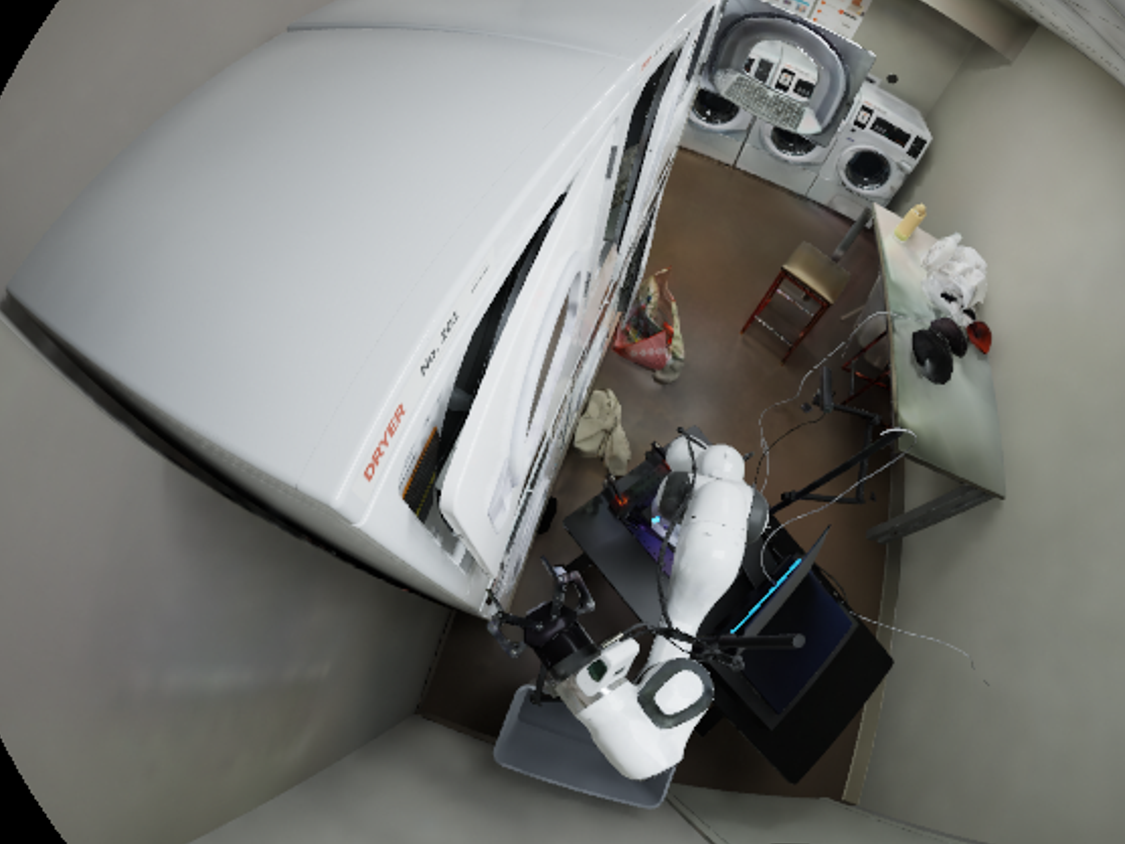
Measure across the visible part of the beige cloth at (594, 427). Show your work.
Physical span ≈ 25.9 cm
Opposite edges: (578, 422), (626, 438)
Span in the image = √((626 − 578)² + (438 − 422)²) = 51 px
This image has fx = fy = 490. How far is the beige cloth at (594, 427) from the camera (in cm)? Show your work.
Distance = focal length × physical span ÷ span in the image = 490 × 25.9 ÷ 51 = 248.8 cm
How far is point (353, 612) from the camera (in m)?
0.802
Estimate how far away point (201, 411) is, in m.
0.251
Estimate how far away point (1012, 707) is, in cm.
126.2
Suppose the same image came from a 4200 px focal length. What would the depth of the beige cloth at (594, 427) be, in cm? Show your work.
Distance = focal length × physical span ÷ span in the image = 4200 × 25.9 ÷ 51 = 2132.9 cm
